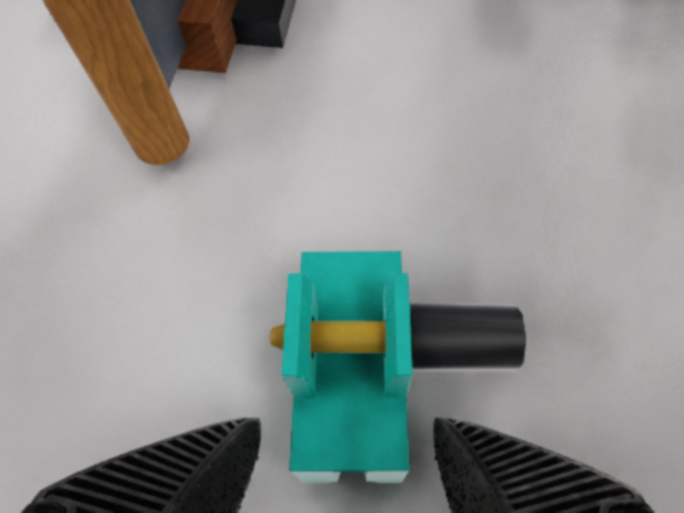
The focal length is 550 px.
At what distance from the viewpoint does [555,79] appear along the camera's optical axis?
23.7cm

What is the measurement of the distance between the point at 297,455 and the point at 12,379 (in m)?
0.11

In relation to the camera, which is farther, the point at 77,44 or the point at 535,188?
the point at 535,188

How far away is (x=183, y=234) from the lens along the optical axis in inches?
8.23

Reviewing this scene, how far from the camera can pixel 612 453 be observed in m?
0.17

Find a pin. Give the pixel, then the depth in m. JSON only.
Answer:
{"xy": [469, 332], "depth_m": 0.133}

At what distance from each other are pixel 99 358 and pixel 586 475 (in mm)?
153

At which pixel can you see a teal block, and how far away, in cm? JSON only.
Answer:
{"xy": [365, 425], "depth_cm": 14.3}

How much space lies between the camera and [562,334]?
0.18 meters

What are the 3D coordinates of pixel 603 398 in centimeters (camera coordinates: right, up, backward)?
(8.4, -4.6, -17.4)

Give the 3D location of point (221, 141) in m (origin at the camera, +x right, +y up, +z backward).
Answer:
(-0.049, 0.047, -0.228)

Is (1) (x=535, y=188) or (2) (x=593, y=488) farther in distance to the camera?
(1) (x=535, y=188)

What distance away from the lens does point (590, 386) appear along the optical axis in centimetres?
17.6

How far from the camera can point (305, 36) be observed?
254mm

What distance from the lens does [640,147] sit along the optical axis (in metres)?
0.22

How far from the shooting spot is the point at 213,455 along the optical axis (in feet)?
0.37

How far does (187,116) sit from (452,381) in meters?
0.15

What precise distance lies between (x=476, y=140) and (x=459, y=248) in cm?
5.1

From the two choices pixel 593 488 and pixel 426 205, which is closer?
pixel 593 488
